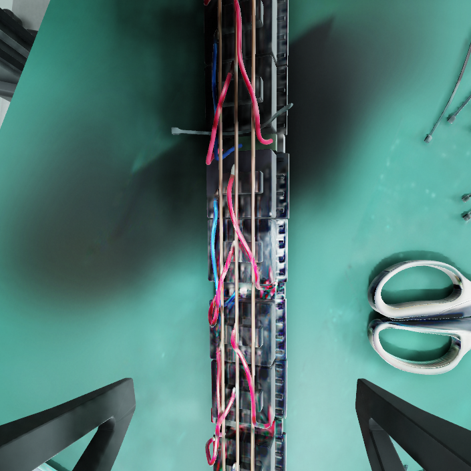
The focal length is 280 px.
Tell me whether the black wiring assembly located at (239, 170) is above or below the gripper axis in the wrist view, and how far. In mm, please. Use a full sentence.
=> In the tool frame, the up-or-down offset from the tool line to the black wiring assembly located at (239, 170) is 93 mm up.
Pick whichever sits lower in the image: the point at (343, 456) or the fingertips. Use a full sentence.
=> The point at (343, 456) is lower in the image.
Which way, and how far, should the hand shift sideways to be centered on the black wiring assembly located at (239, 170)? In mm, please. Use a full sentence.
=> To line the gripper up with the black wiring assembly located at (239, 170), it needs to move 9 mm left.
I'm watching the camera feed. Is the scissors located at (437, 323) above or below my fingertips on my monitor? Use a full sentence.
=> In the shot, the scissors located at (437, 323) is above the fingertips.
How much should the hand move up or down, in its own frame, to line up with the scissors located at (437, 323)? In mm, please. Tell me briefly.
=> Shift 14 mm down.
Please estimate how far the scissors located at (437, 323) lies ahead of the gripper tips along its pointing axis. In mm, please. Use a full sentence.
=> The approach-axis offset between the TCP and the scissors located at (437, 323) is 91 mm.
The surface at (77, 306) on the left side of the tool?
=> Yes.
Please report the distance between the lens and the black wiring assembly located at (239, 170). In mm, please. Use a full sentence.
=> The camera sees the black wiring assembly located at (239, 170) at a depth of 182 mm.
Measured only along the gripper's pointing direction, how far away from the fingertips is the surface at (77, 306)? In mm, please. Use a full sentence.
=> Looking down the gripper's axis, the fingertips are behind the surface at (77, 306) by 100 mm.
